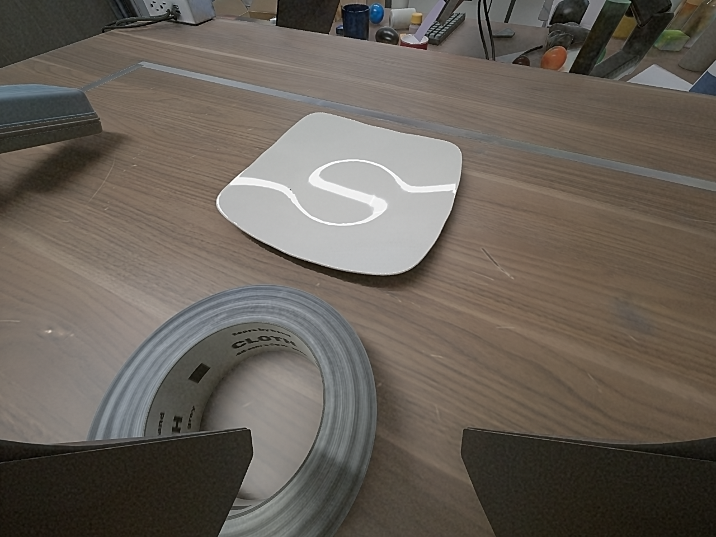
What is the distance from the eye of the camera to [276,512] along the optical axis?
4.33 inches

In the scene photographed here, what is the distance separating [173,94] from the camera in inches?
16.87

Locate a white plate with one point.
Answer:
(338, 170)

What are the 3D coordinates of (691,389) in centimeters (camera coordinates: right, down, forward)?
(22.4, 8.1, 18.3)

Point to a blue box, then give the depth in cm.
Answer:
[85, 126], 31.3 cm

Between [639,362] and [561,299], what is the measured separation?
0.061 meters

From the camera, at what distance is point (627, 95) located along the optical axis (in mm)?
418

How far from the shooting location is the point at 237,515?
110mm

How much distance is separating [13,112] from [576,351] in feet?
1.743

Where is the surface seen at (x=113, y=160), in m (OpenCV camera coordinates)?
(-0.298, -0.131, 0.332)

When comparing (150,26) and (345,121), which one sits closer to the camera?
(345,121)

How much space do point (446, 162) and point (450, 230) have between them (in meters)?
0.082

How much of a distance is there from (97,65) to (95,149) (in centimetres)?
29.9

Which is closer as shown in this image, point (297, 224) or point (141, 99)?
point (297, 224)

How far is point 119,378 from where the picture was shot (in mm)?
139

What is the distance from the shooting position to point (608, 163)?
32.3cm

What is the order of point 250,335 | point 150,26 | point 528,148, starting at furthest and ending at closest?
point 150,26 → point 528,148 → point 250,335

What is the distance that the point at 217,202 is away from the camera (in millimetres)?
250

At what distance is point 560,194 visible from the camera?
293 mm

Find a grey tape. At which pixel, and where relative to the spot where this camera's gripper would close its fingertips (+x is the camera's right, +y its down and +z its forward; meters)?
(173, 373), offset (-0.098, -0.005, 0.048)
